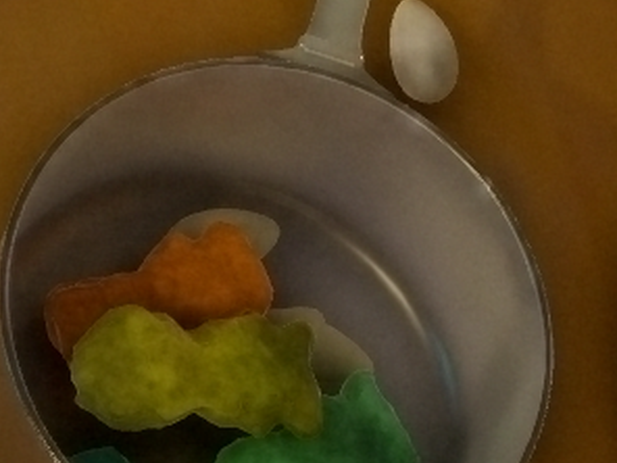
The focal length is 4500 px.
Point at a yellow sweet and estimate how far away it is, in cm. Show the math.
Pixel: (249, 368)
Opposite edges: (71, 365), (314, 376)
Apparent size = √((314 - 71)² + (376 - 365)²) = 243 px
True size ≈ 2.7 cm
Depth = focal length · true size / apparent size = 4500 · 2.7 / 243 = 50.0 cm
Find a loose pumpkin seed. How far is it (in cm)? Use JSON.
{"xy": [424, 76], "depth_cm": 52.2}
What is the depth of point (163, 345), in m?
0.484
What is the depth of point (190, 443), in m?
0.495
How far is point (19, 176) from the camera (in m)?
0.506
